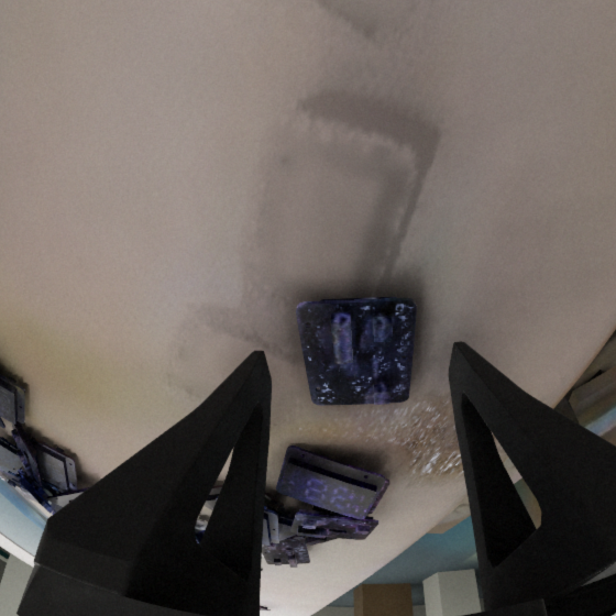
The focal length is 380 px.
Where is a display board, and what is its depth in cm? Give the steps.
Pixel: (374, 342)
Edges: (302, 352), (413, 350)
Size in the image = √((413 − 302)² + (352 − 350)²) = 111 px
Actual size ≈ 3.3 cm
Depth = focal length × actual size ÷ size in the image = 380 × 3.3 ÷ 111 = 11.3 cm
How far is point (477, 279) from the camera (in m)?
0.105
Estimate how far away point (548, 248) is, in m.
0.100
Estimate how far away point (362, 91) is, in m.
0.076
